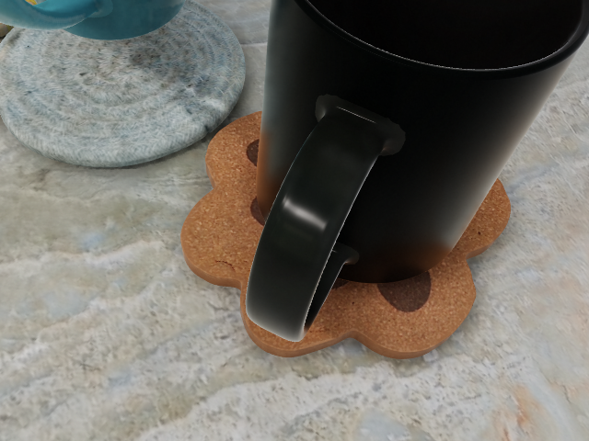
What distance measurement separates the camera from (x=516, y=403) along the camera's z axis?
19.0cm

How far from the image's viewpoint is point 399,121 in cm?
13.2

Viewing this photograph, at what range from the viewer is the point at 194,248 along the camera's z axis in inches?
7.93

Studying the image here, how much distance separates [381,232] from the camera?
17.1cm

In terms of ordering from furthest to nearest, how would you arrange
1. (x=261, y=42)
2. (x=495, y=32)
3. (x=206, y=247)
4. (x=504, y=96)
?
(x=261, y=42) > (x=206, y=247) > (x=495, y=32) > (x=504, y=96)

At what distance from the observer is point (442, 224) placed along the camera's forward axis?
0.566 feet

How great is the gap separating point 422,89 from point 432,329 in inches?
3.81

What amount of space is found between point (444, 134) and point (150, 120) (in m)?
0.137

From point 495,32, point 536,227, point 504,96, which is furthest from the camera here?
point 536,227

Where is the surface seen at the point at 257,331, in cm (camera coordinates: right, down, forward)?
(-1.2, 3.6, 18.6)

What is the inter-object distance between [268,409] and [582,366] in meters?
0.110

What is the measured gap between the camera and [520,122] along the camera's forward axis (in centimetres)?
14.1

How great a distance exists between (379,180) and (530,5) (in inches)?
2.77

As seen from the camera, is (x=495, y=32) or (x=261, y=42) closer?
(x=495, y=32)

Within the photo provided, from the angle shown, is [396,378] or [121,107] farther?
[121,107]

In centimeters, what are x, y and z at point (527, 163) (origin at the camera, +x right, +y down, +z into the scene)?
(10.2, -2.5, 25.1)

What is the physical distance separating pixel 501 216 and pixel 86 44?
0.190 meters

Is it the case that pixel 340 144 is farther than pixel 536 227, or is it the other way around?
pixel 536 227

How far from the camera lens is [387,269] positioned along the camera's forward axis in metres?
0.189

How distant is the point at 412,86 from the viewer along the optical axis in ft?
0.404

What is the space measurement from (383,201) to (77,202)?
4.73 inches

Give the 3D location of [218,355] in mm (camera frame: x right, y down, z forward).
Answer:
(-25, 44, 188)

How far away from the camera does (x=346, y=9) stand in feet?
0.631
